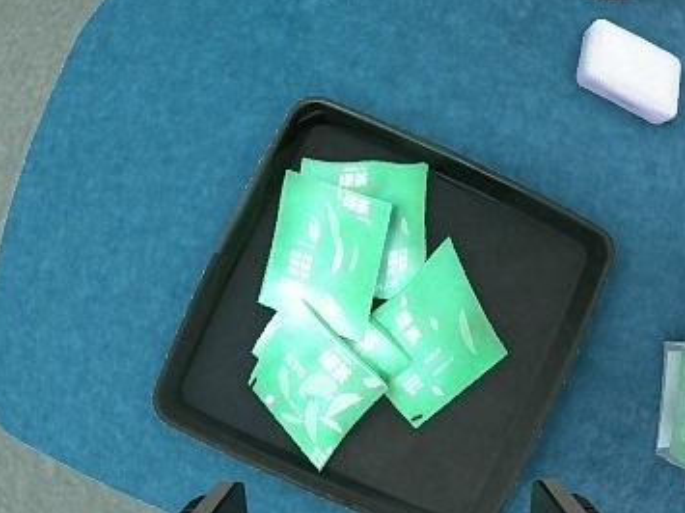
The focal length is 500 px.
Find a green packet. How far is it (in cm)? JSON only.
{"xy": [328, 402], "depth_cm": 37.1}
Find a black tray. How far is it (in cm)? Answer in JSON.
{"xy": [425, 488], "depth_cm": 39.3}
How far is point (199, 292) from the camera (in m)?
0.351
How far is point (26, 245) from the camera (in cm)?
37.5
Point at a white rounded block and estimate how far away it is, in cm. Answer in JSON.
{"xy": [612, 62], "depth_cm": 34.3}
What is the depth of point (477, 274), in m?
0.381
